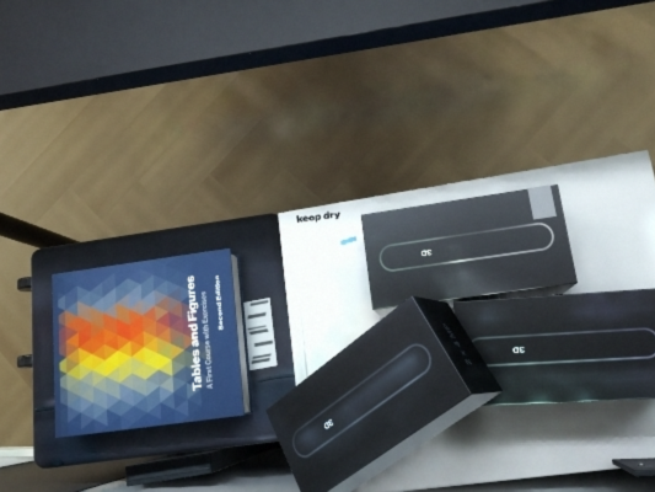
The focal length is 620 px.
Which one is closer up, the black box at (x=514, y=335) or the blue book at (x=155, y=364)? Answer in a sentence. Of the black box at (x=514, y=335) and the blue book at (x=155, y=364), the camera is closer to the black box.
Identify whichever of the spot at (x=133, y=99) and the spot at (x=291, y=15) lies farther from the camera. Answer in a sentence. Comparing how far the spot at (x=133, y=99) and the spot at (x=291, y=15) are from the camera, the farther is the spot at (x=133, y=99).
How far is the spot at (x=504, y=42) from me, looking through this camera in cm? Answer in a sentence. In this image, the depth of the spot at (x=504, y=42) is roughly 131.3 cm.
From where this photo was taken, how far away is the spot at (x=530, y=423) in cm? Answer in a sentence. Along the camera's viewing axis, the spot at (x=530, y=423) is 64.3 cm out.
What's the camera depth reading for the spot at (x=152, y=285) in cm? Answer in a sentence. The camera sees the spot at (x=152, y=285) at a depth of 78.4 cm.
